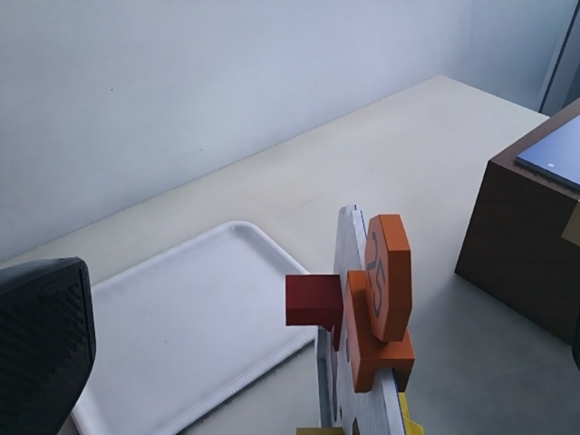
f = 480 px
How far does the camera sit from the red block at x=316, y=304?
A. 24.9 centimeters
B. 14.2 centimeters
A. 24.9 centimeters
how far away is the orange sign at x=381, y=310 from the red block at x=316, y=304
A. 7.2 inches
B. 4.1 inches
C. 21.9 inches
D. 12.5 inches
B. 4.1 inches
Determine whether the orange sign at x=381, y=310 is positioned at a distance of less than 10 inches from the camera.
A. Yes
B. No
A. Yes
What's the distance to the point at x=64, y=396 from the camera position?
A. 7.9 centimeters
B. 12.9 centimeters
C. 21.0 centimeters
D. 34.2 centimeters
A. 7.9 centimeters
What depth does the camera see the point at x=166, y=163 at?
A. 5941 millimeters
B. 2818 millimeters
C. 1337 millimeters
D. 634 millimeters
D. 634 millimeters
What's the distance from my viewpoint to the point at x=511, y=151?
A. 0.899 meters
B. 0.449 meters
B. 0.449 meters
